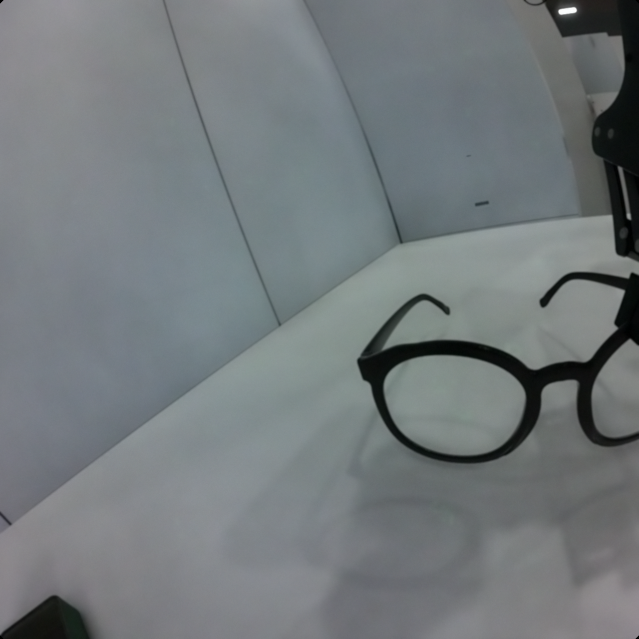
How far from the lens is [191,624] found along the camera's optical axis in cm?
7.5

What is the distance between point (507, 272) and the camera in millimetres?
304

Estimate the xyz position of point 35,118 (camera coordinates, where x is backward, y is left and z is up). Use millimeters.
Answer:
(-165, 281, 199)

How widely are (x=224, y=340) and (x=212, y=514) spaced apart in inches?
8.96

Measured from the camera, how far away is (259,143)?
0.38 meters

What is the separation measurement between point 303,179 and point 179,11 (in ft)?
1.16

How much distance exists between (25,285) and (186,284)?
171mm

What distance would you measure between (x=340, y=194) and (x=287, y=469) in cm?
47.2

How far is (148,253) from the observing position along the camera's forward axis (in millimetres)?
277

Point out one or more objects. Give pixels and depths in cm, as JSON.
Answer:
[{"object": "black glasses", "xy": [450, 382], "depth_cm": 9.2}]

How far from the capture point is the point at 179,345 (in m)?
0.30

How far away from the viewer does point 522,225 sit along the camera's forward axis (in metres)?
0.47

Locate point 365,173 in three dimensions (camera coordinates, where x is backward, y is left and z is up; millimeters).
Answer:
(-585, -95, 299)

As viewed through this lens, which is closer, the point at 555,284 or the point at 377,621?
the point at 377,621

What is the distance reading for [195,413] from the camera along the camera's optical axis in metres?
0.26

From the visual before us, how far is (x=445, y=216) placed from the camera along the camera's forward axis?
59.0 centimetres

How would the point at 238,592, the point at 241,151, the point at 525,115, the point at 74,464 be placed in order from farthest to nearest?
1. the point at 525,115
2. the point at 241,151
3. the point at 74,464
4. the point at 238,592

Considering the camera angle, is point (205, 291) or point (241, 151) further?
point (241, 151)
